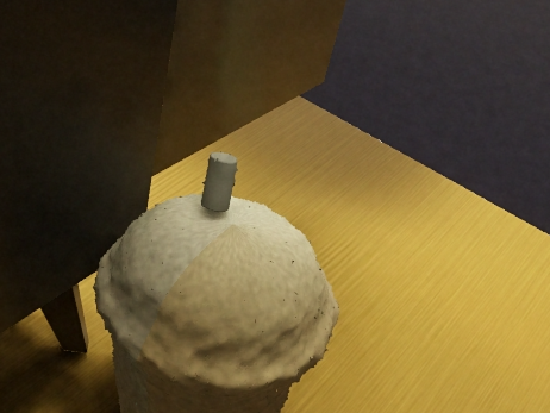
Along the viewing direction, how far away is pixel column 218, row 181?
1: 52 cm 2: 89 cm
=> 1
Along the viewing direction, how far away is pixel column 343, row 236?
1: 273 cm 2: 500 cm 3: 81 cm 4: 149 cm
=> 3
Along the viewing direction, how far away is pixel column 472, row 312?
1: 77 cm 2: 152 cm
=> 1
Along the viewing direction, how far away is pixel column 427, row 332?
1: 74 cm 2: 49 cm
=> 1
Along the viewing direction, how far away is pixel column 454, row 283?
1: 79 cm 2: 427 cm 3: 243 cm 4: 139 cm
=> 1
